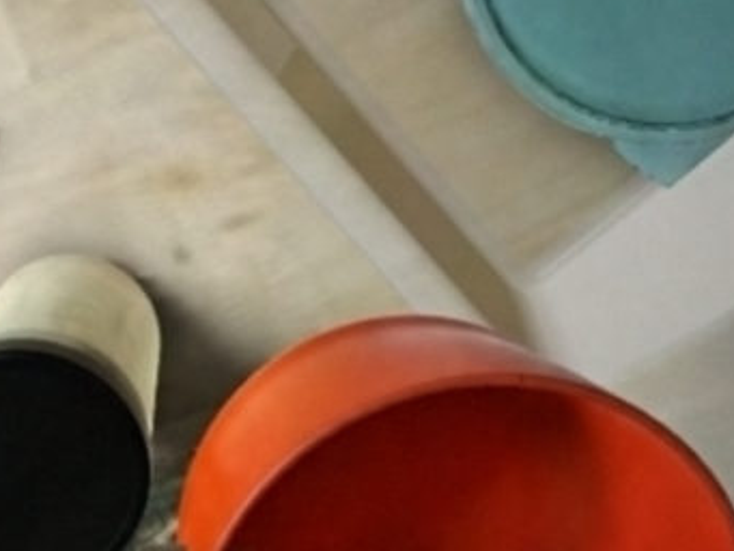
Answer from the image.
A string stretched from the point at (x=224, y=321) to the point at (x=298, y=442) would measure 181 mm.
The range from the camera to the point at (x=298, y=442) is 139 mm.
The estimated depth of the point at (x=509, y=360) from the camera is 150 mm.
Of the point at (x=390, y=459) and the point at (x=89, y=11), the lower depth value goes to the point at (x=390, y=459).
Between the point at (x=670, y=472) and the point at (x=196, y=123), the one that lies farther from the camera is the point at (x=196, y=123).
